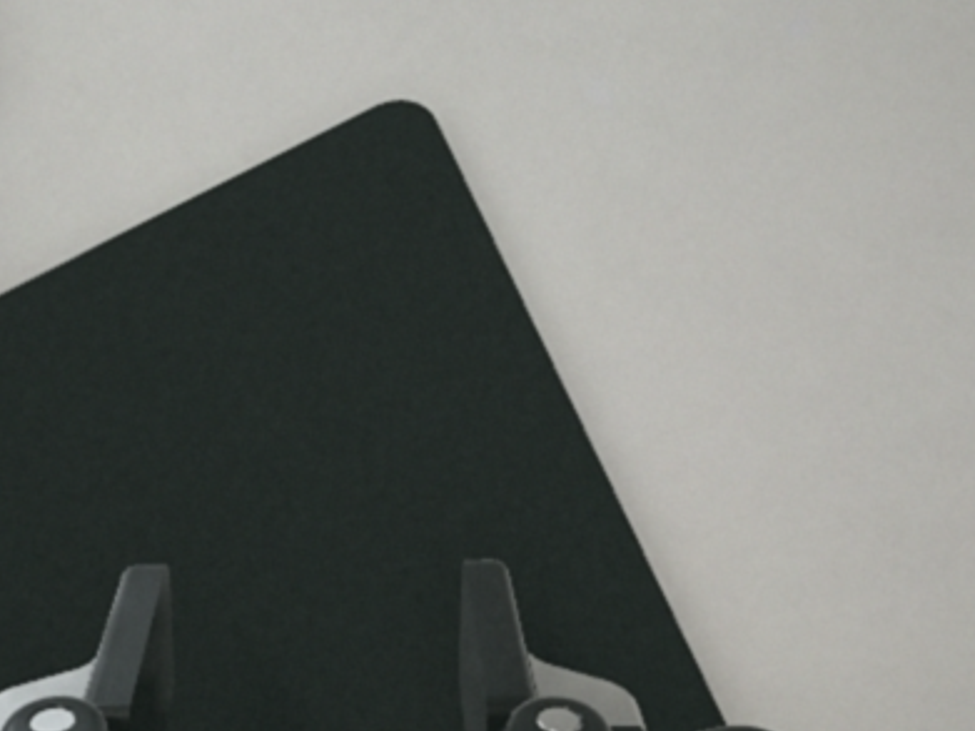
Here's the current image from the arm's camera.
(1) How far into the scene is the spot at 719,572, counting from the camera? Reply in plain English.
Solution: The spot at 719,572 appears at a camera distance of 22.4 cm.
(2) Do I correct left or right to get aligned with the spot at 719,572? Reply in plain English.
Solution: Relative to my fingers, the spot at 719,572 is on my right.
